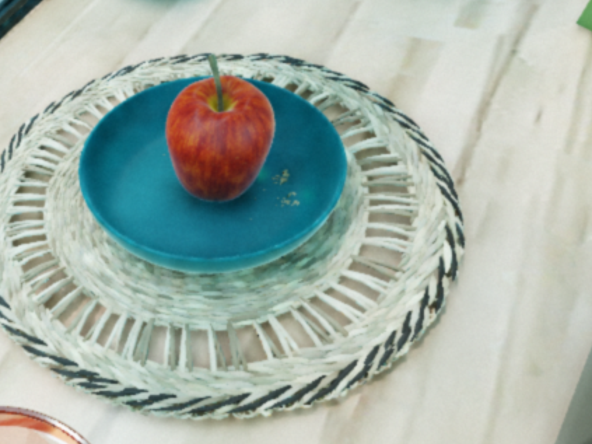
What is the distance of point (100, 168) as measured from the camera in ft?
1.376

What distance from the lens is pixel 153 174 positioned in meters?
0.438

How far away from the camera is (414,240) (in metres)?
0.429

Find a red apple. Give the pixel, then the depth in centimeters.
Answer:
[230, 123], 36.4 centimeters

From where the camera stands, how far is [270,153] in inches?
18.48

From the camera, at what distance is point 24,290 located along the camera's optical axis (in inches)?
13.81

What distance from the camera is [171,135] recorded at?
1.227 feet

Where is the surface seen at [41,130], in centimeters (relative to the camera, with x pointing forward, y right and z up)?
(46.7, -23.6, 8.5)

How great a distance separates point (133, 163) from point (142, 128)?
1.40 inches

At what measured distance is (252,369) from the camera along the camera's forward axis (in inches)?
13.36

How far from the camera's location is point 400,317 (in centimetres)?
38.4

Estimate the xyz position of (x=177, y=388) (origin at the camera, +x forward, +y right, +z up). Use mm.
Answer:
(323, -77, -104)

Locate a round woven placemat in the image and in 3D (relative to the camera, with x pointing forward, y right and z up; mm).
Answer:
(203,392), at (324, -60, -106)
